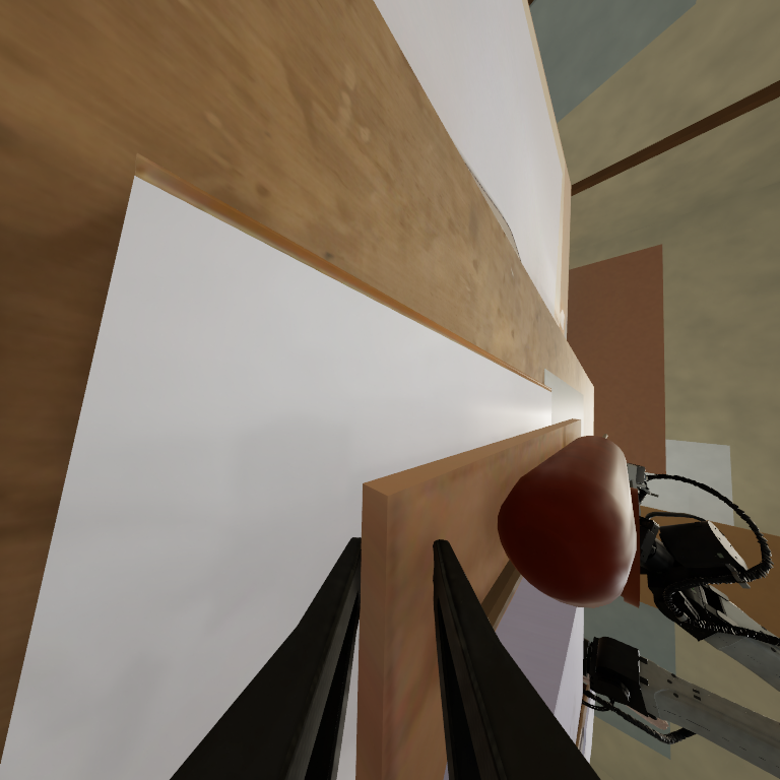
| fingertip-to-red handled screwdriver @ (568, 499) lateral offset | 7.3 cm right |
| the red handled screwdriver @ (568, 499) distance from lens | 10.1 cm |
